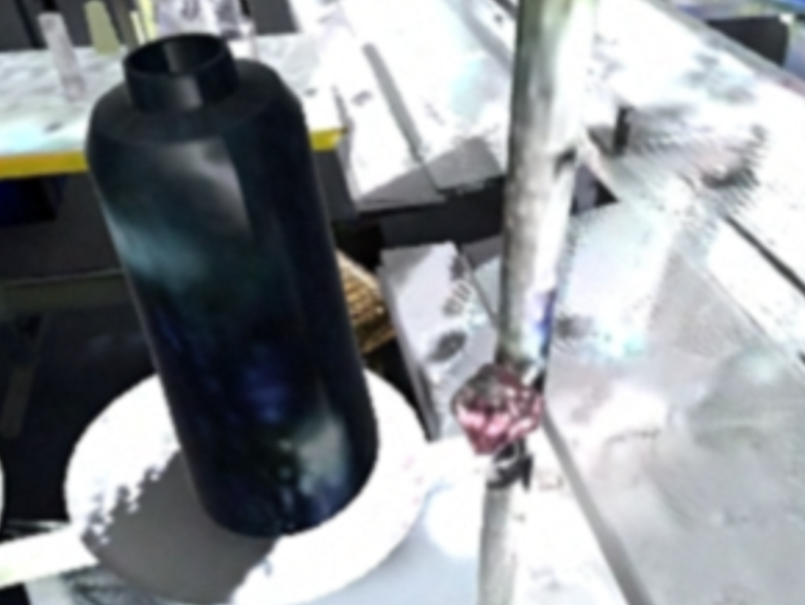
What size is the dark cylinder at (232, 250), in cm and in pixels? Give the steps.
Real size: about 14.1 cm
Opposite edges: (163, 36), (320, 523)
Apparent size = sqrt((320 - 163)^2 + (523 - 36)^2) = 512 px
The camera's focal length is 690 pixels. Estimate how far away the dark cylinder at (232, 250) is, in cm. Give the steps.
Distance from the camera = focal length * real size / apparent size = 690 * 14.1 / 512 = 19.0 cm
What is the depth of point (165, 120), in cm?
14.5
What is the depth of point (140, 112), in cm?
14.7
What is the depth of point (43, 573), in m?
0.240
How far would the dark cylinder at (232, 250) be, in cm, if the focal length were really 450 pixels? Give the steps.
Distance from the camera = focal length * real size / apparent size = 450 * 14.1 / 512 = 12.4 cm
